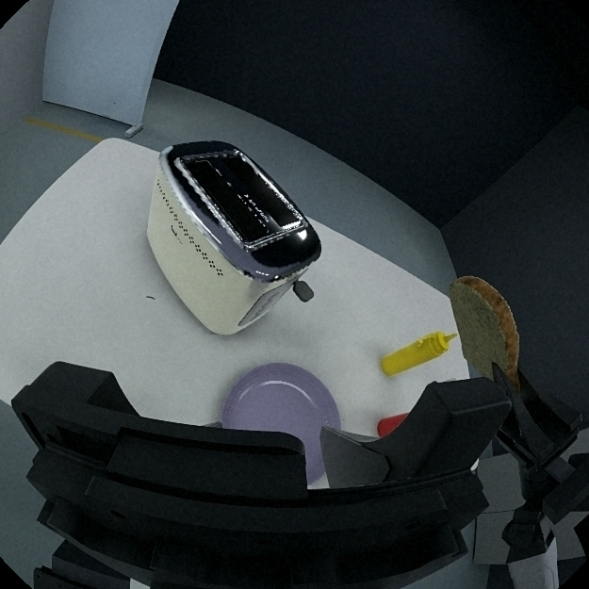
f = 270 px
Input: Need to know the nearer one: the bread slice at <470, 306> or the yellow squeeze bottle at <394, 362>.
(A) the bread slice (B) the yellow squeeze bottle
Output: A
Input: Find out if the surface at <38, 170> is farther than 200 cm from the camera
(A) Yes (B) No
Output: B
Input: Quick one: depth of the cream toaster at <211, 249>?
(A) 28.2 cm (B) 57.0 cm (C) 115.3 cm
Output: A
